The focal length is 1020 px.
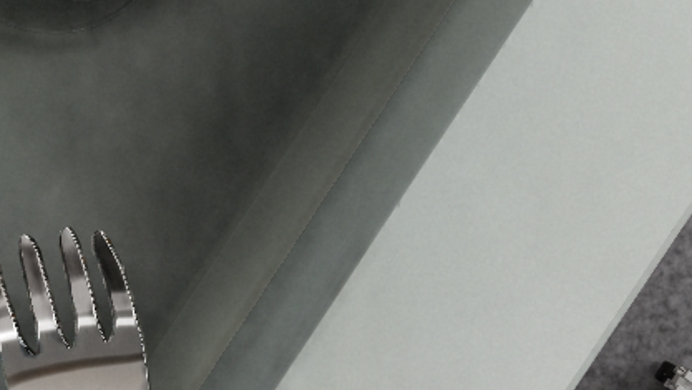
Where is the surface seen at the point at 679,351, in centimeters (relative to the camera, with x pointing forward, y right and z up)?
(87.7, 27.9, -13.0)

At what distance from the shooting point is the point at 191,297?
0.794ft

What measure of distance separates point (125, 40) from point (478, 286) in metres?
0.108

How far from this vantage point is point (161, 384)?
211mm

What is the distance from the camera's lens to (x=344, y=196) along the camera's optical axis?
0.599 feet

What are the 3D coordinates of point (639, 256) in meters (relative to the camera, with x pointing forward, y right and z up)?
(0.195, 0.055, -0.011)

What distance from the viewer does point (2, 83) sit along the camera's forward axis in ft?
0.791

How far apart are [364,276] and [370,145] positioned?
0.025 metres

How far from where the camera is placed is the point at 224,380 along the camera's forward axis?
18.3 centimetres

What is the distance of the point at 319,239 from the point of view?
18.3 centimetres

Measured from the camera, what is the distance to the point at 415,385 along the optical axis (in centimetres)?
19.3

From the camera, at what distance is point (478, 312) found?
0.633 ft

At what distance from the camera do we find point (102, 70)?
243 millimetres

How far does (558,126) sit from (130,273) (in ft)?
0.369

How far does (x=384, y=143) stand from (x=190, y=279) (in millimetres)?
85

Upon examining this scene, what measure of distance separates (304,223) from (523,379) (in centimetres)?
5.1

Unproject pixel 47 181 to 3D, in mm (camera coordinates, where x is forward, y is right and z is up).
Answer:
(244, -72, 3)
